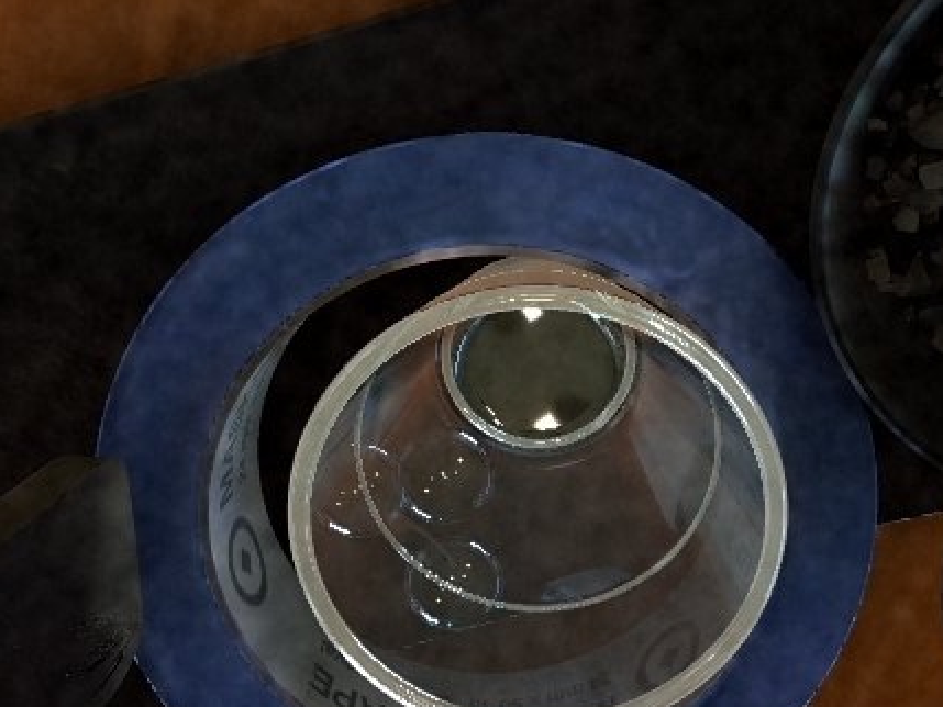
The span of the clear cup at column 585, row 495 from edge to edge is 51mm.
